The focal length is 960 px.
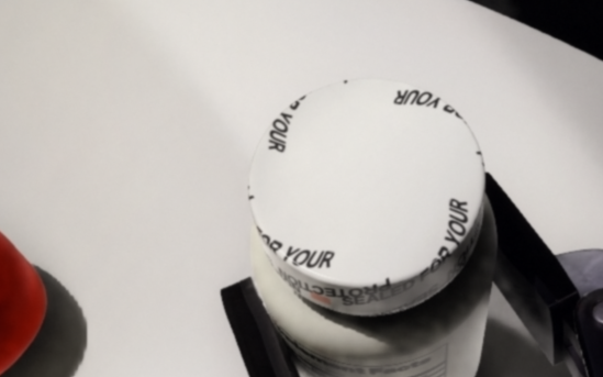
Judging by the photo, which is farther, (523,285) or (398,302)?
(523,285)

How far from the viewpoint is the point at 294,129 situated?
16.4cm

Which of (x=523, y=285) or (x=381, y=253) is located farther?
(x=523, y=285)

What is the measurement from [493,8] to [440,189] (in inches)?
41.43

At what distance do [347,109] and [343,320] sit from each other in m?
0.037

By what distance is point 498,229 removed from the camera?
188 mm

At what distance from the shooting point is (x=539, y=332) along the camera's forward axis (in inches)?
7.39

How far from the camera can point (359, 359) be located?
170mm

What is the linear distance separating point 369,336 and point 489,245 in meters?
0.027

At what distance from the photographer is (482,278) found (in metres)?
0.169

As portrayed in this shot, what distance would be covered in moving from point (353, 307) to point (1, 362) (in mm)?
103

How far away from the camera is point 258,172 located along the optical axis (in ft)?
0.528

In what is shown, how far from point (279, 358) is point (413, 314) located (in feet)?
0.096

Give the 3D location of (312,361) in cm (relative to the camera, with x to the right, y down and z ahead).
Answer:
(0.2, 3.3, 18.2)

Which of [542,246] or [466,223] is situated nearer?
[466,223]

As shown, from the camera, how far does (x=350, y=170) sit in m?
0.159

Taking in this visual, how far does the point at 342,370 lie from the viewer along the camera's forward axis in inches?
7.03

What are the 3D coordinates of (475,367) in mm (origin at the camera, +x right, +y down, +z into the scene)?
(39, 40, 213)

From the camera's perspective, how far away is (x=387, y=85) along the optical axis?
166 millimetres

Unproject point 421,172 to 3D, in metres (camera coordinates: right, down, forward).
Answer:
(0.020, -0.003, 0.157)
